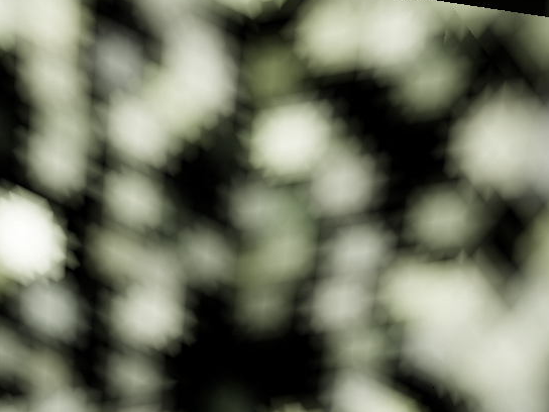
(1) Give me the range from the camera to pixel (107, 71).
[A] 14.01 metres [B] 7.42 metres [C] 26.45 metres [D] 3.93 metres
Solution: D
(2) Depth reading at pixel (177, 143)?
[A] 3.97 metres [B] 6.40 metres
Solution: A
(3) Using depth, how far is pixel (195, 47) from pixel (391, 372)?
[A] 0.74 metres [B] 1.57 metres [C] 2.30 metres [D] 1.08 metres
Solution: A
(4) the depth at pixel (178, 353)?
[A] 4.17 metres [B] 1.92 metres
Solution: A
